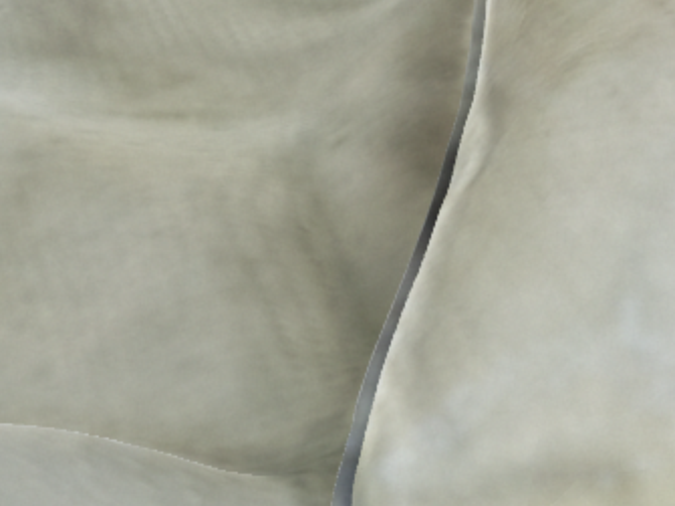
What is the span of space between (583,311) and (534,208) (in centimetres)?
2.6

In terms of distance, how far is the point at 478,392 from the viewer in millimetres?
225

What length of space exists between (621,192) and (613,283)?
0.02 metres

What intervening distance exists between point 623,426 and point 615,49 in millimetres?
69

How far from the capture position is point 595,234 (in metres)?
0.23

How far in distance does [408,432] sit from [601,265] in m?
0.04

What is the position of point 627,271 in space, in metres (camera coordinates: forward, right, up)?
(0.225, 0.040, -0.003)

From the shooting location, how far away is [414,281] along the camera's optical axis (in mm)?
263

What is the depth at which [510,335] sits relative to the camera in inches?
9.01

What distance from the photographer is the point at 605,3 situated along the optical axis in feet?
0.90

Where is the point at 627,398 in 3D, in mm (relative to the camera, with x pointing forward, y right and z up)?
(216, 38, -19)

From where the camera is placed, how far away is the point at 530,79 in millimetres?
273

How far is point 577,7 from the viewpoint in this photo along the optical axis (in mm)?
279

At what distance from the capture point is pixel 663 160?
9.26 inches

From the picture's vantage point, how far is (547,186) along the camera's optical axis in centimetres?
24.7

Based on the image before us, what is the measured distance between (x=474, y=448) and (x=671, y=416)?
27mm

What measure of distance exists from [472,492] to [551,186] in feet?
0.17

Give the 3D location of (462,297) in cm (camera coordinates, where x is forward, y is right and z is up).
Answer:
(24.2, 1.8, -0.7)
